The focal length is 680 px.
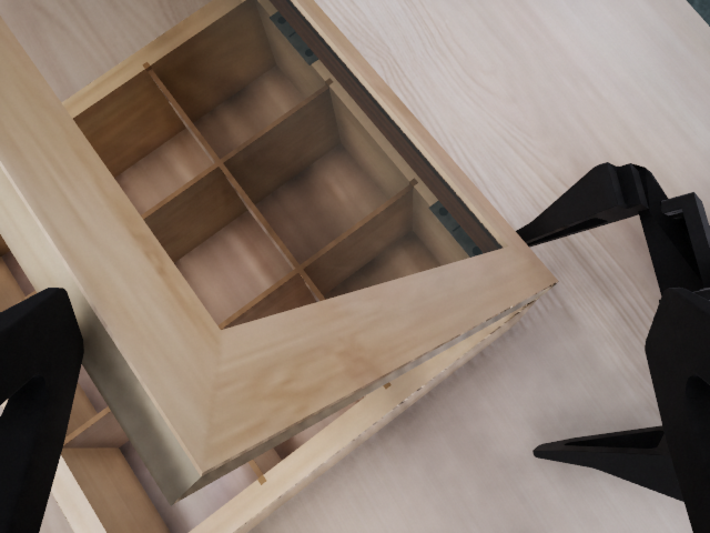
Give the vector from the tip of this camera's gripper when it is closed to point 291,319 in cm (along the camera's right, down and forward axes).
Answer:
(-1.6, 0.3, 3.7)

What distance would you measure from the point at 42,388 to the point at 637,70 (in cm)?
41.0

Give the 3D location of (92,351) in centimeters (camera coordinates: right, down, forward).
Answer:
(-4.6, 1.5, 11.9)

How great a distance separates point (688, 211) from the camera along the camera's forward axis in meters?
0.278

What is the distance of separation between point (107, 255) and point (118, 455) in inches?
10.88

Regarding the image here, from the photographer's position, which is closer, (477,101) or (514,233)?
(514,233)

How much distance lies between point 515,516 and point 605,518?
0.046m

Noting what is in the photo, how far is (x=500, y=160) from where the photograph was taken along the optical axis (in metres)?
0.411

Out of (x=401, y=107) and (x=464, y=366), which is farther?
(x=464, y=366)

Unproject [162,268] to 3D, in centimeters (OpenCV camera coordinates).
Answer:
(-3.8, 0.0, 13.6)

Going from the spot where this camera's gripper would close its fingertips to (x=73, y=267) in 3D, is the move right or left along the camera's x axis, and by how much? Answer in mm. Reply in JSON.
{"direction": "left", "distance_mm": 52}

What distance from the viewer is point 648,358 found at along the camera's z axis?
0.118 meters

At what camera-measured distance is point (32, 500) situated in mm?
102

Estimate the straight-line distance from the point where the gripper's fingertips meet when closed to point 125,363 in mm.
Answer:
41

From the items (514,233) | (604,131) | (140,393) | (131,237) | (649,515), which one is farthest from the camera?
(604,131)

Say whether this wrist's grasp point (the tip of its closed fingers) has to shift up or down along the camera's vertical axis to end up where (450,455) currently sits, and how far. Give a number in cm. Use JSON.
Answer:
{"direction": "down", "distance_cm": 9.4}

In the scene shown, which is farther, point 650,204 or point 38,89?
point 650,204

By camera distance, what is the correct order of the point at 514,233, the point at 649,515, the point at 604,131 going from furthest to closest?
the point at 604,131 > the point at 649,515 > the point at 514,233

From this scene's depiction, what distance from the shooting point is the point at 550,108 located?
0.417m

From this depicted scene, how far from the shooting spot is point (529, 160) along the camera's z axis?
0.410 metres

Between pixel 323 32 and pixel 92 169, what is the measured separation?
0.209 m

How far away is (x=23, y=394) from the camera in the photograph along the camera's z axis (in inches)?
4.14

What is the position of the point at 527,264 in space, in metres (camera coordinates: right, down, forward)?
(0.074, -0.001, 0.292)

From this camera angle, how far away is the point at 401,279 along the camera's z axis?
0.664 feet

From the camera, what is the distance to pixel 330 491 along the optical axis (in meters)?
0.369

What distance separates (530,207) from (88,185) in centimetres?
30.9
